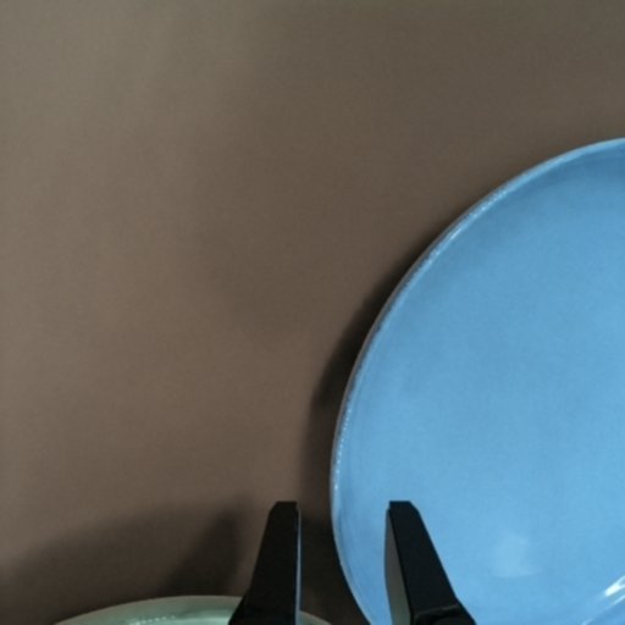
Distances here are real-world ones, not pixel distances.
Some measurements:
d(the point at (294, 421), the point at (81, 32)) = 5 inches.
more remote of the point at (272, 307) and the point at (137, 143) = The point at (272, 307).
depth of the point at (126, 183) = 6 inches.
deeper object, the point at (81, 32) vs the point at (294, 421) = The point at (294, 421).
Euclidean the point at (272, 307)–the point at (126, 183) = 2 inches.
the point at (233, 182) distance to camera = 6 inches.
